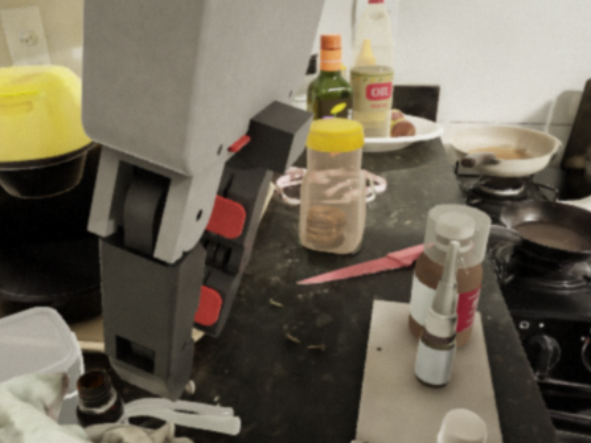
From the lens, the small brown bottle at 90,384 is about 33.2cm away.
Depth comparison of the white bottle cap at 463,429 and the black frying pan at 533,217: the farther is the black frying pan.
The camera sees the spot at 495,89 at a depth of 108.4cm.
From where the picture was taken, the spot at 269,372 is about 42.7cm away.
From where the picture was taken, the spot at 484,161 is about 90.1cm away.
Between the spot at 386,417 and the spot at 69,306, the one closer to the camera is the spot at 386,417.
